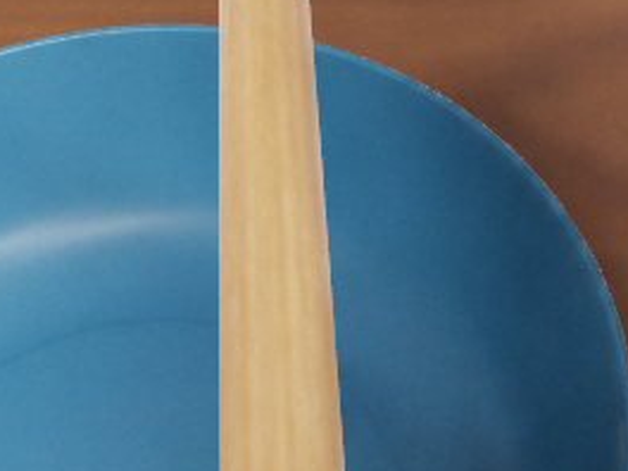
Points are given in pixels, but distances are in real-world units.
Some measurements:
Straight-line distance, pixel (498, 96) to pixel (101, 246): 98 mm.
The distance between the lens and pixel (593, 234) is 385 mm.
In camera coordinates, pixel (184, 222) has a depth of 393 mm.
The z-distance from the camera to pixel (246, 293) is 104 mm.
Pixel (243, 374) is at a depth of 98 mm.
